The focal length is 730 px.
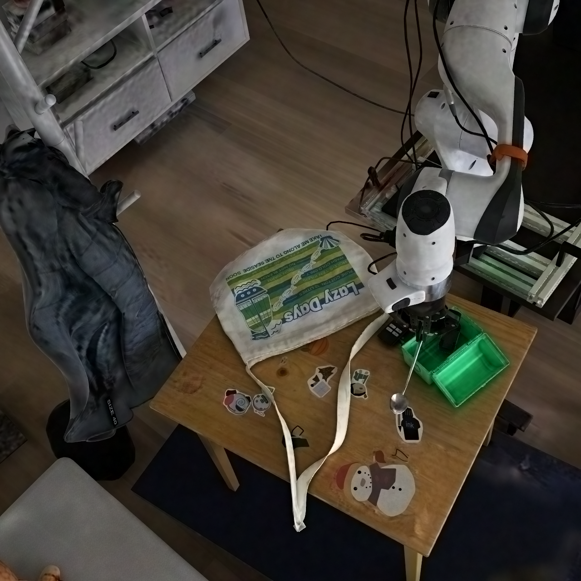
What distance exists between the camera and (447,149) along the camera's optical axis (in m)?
1.565

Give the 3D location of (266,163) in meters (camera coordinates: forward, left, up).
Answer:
(3.142, 0.102, 0.545)

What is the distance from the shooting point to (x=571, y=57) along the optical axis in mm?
2177

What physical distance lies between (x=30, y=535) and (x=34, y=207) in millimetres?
994

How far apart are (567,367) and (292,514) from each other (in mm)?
1131

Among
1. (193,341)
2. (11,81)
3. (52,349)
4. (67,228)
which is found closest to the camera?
(11,81)

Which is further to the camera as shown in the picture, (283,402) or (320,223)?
(320,223)

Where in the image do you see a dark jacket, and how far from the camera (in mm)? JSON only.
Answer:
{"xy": [102, 284], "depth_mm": 1392}

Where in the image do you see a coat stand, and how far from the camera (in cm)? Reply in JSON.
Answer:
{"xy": [30, 106], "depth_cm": 120.7}

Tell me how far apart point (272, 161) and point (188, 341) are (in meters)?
0.925

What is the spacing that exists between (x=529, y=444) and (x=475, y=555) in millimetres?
674

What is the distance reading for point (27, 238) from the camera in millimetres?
1271

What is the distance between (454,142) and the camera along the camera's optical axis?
152.9 centimetres

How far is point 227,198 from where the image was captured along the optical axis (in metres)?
3.051

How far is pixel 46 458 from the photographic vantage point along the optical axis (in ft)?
8.074

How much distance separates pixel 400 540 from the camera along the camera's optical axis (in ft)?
4.059

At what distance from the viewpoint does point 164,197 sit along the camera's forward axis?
309.7cm

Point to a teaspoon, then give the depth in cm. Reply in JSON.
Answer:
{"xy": [396, 406], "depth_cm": 127.1}

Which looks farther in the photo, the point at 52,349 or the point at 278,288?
the point at 278,288

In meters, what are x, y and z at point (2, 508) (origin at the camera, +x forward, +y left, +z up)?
(2.377, 0.932, -0.705)

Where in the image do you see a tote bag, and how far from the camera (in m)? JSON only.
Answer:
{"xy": [293, 272], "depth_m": 1.583}
